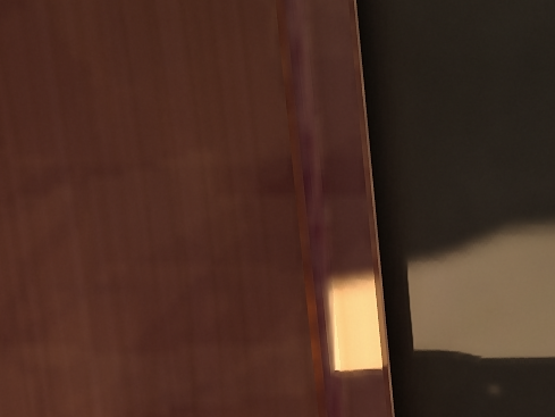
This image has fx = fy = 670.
Q: So how far away from us is the spot at pixel x=244, y=345 in this picture, in m? Digits only.
A: 0.145
Q: How long would a straight line from the spot at pixel x=158, y=273 to the spot at pixel x=129, y=38 be, in m? Digits only.
A: 0.051
Q: Determine whether the spot at pixel x=152, y=98 is positioned at a distance of less than 0.3 m from the camera.
A: Yes
Q: Tell me if the spot at pixel x=20, y=48 is nearer to the camera than 0.075 m.
A: No
Q: Compute the depth of the spot at pixel x=158, y=273 in camera coordinates. Report lengths in m. Digits only.
A: 0.148
Q: Is the spot at pixel x=129, y=38 less than 0.3 m out from the lens?
A: Yes
Q: What is the distance between the camera and the spot at pixel x=352, y=1, in m? Digits only.
A: 0.133
